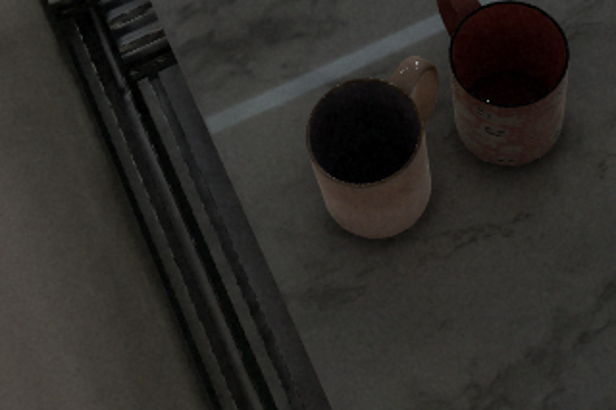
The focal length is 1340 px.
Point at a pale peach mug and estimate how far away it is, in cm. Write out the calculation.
Pixel: (364, 187)
Edges: (306, 140), (427, 149)
Apparent size = sqrt((427 - 306)^2 + (149 - 140)^2) = 121 px
Physical size ≈ 8.8 cm
Depth = focal length * physical size / apparent size = 1340 * 8.8 / 121 = 97.5 cm
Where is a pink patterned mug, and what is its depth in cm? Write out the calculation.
Pixel: (505, 122)
Edges: (450, 78), (569, 60)
Apparent size = sqrt((569 - 450)^2 + (78 - 60)^2) = 120 px
Physical size ≈ 8.7 cm
Depth = focal length * physical size / apparent size = 1340 * 8.7 / 120 = 97.1 cm
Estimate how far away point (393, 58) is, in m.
1.118
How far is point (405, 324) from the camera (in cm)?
101.6
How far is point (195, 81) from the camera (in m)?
1.129
